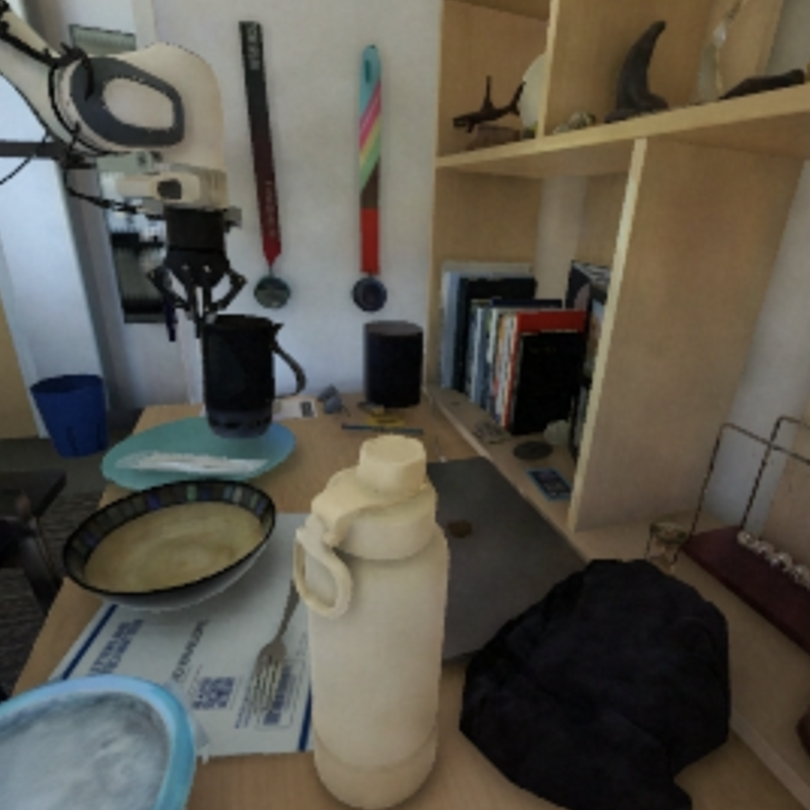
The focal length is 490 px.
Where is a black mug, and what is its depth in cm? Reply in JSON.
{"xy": [228, 382], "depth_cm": 71.9}
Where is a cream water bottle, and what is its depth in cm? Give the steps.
Position in the image: (355, 672)
Opposite edges: (311, 660), (440, 669)
Apparent size = sqrt((440 - 311)^2 + (669 - 660)^2) = 129 px
True size: about 8.4 cm
Distance from the camera = focal length * true size / apparent size = 490 * 8.4 / 129 = 31.9 cm
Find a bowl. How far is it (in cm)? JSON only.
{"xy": [128, 554], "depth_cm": 54.2}
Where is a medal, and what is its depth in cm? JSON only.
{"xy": [370, 134], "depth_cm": 103.8}
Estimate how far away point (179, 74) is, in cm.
58.7
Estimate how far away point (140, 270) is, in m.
2.302
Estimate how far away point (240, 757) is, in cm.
37.2
